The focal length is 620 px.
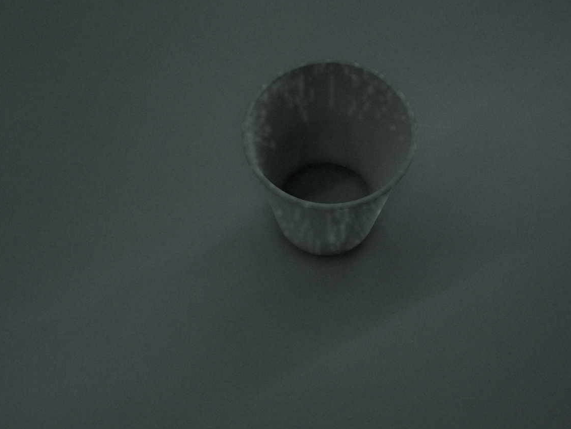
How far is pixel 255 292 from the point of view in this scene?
0.32m

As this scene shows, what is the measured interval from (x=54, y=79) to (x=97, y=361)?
0.575 ft

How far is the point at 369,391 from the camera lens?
0.974 feet

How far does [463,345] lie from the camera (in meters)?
0.30

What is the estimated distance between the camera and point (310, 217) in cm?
26.6

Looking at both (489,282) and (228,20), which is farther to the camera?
(228,20)

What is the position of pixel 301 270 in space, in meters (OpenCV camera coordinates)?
(0.008, 0.029, 0.323)

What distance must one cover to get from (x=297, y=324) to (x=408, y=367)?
0.189 feet

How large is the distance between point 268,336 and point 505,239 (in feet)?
0.44

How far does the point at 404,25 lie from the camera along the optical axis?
0.39 metres

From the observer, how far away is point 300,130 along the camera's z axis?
31.1cm

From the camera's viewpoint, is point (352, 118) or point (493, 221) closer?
point (352, 118)

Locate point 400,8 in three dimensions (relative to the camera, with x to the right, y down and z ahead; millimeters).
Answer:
(73, -130, 391)

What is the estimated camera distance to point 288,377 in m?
0.30

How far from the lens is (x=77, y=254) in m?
0.33

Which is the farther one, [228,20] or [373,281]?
[228,20]

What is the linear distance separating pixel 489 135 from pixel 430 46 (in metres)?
0.07
